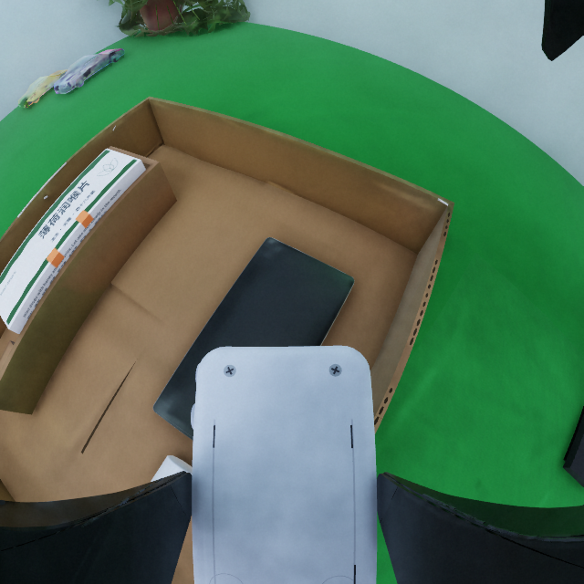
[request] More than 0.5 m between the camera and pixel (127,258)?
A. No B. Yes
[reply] A
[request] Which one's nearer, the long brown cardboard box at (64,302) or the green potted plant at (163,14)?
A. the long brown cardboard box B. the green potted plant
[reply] A
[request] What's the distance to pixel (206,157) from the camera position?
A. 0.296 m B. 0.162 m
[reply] A
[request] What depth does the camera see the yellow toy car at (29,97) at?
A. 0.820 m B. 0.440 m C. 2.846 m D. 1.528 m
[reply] B
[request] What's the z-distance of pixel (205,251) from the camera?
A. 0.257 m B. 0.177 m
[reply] A
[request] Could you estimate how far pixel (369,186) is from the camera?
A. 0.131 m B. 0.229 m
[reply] B
